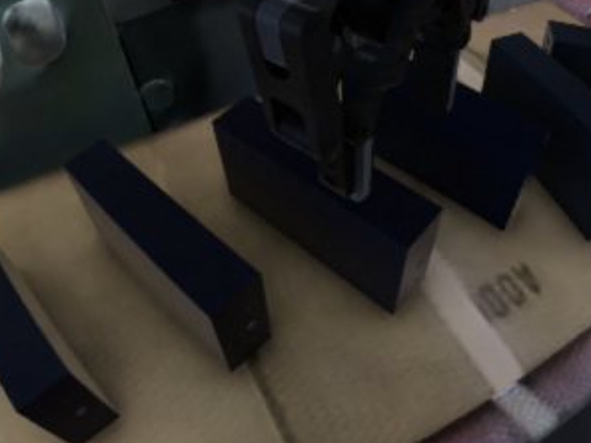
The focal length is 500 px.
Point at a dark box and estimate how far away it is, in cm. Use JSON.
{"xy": [208, 290], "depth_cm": 24.0}
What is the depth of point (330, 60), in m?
0.138
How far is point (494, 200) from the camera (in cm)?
30.9
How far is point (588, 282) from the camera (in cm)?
27.7
